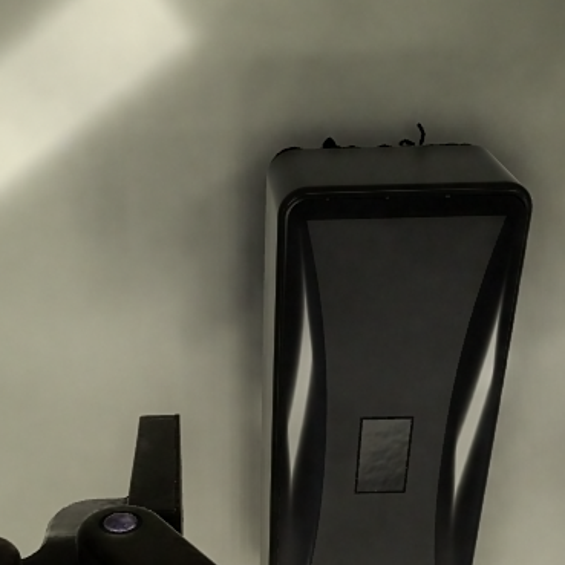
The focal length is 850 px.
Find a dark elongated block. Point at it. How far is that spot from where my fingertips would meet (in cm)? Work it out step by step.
Where the fingertips would meet: at (369, 438), depth ≈ 16.6 cm
Dark elongated block: at (363, 248), depth ≈ 16.1 cm
Forward = object depth - fingertip depth = 16.1 - 16.6 = -0.5 cm
Right of the fingertips ≈ -0.2 cm
Down from the fingertips ≈ -3.7 cm
Straight-line distance = sqrt(forward^2 + right^2 + down^2) = sqrt((-0.5)^2 + (-0.2)^2 + (-3.7)^2) = 3.7 cm
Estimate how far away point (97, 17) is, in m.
0.170
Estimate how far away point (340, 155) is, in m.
0.173
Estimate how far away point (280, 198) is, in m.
0.160
